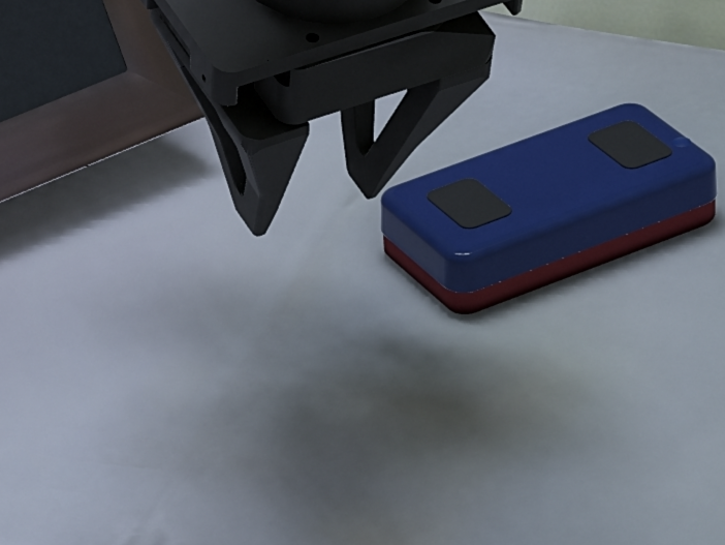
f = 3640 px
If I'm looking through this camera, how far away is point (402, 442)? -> The camera is 111.5 cm from point (402, 442).
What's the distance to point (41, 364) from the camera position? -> Around 116.0 cm.
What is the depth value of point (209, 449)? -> 111.7 cm, roughly.
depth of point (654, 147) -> 120.5 cm, roughly.
